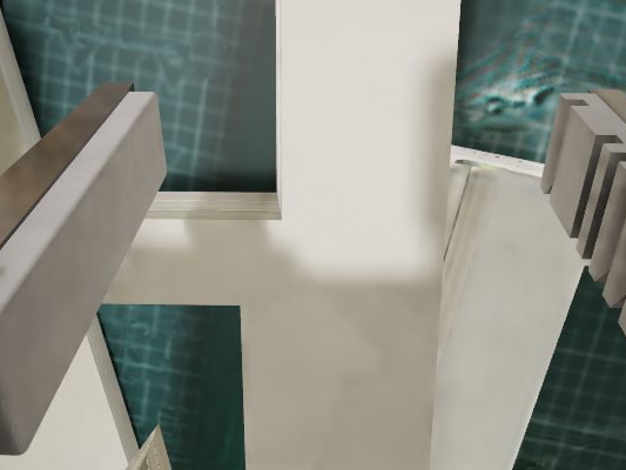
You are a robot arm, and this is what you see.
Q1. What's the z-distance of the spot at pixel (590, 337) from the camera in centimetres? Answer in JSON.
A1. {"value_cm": 30.1}

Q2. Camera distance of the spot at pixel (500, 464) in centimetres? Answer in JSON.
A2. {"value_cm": 16.1}

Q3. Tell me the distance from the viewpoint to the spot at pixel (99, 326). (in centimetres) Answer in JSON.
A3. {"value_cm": 30.7}

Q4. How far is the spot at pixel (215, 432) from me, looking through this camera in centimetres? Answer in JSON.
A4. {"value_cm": 32.4}

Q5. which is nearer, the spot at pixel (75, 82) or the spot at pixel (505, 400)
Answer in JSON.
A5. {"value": "spot at pixel (505, 400)"}

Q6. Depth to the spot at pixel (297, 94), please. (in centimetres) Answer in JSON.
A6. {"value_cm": 9.1}

